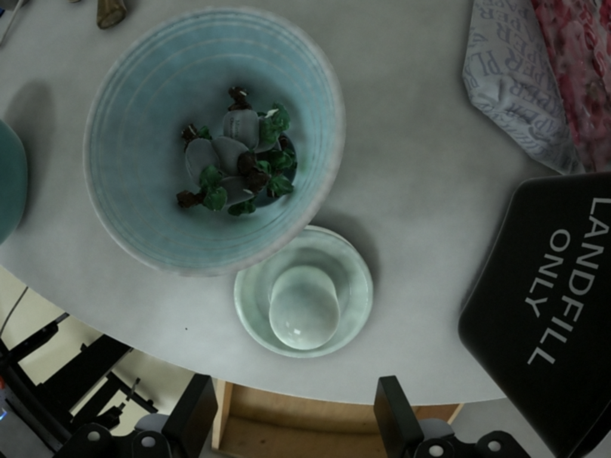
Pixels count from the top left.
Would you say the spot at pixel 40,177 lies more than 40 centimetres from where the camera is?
no
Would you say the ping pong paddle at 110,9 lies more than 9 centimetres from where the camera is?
yes
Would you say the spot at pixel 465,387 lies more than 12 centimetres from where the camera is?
yes
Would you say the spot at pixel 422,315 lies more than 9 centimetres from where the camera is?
yes
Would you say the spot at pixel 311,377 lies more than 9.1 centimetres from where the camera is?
yes
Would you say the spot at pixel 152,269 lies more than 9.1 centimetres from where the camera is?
yes
